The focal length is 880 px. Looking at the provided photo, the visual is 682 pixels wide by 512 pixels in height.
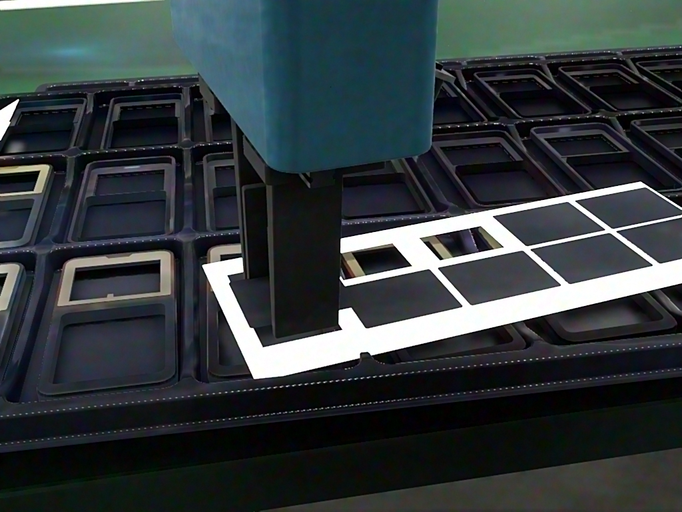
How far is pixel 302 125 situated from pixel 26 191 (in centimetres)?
30.5

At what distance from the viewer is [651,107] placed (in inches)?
22.23

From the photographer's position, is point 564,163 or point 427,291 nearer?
point 427,291

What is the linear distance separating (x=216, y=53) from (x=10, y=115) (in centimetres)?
34.0

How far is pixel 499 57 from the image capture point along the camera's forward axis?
705mm

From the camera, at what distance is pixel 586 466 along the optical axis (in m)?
1.609

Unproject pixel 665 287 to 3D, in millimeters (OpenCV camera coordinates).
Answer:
(138, 13, 375)

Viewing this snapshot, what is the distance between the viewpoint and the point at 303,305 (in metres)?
0.306

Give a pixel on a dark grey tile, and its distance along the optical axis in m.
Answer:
(590,252), 0.380 m

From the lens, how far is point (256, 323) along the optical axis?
1.030 feet

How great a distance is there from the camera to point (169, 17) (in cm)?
98.1

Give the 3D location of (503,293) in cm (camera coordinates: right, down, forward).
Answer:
(6.5, 1.5, 35.2)

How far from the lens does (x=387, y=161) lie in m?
0.507

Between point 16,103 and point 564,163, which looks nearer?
point 564,163

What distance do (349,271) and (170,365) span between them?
0.312 ft

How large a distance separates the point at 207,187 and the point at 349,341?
0.556 feet

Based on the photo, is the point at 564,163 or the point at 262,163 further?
the point at 564,163

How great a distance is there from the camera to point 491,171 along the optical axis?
0.489 m
